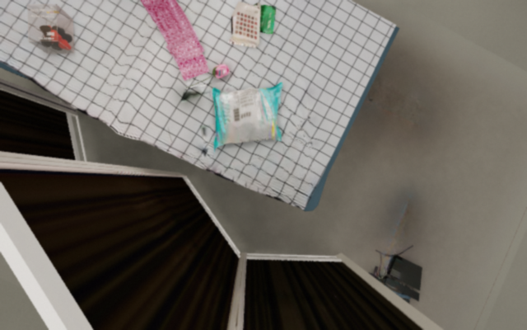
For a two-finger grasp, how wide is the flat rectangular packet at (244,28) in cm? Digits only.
9.5
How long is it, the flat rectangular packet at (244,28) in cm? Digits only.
14.3
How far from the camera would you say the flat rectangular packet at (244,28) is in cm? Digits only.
97.0
